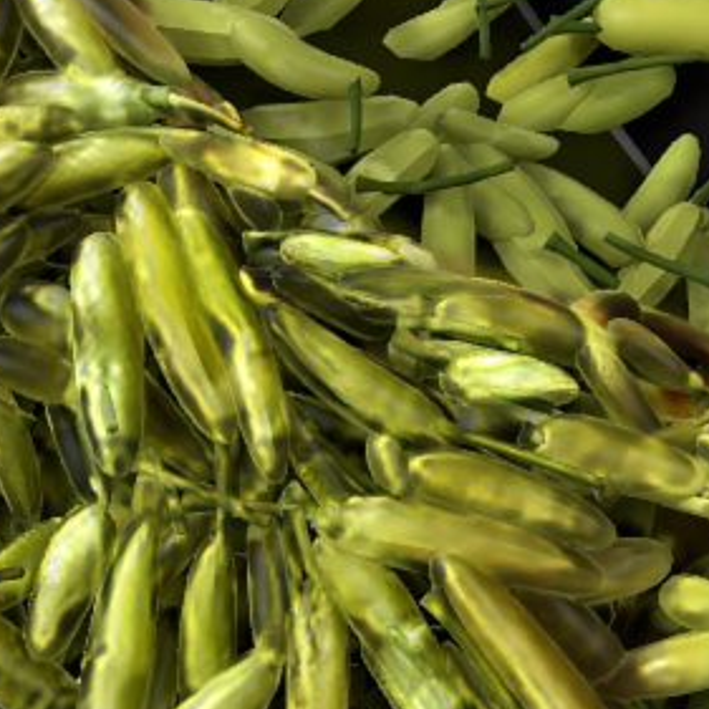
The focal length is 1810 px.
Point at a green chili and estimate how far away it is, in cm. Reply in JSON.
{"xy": [102, 336], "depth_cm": 30.4}
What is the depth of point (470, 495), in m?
0.31
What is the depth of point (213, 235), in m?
0.31
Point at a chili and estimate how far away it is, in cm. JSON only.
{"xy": [563, 445], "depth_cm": 31.1}
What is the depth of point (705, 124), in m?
0.40
